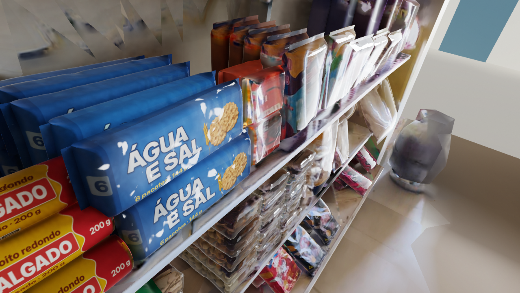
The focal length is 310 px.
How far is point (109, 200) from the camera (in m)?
0.313
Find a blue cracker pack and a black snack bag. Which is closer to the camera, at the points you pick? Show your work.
Blue cracker pack: pixel (161, 155), depth ≈ 35.4 cm
Black snack bag: pixel (310, 251), depth ≈ 121.5 cm
Compare the depths: 35.4 < 121.5
Closer: blue cracker pack
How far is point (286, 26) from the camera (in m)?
0.687
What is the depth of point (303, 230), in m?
1.192
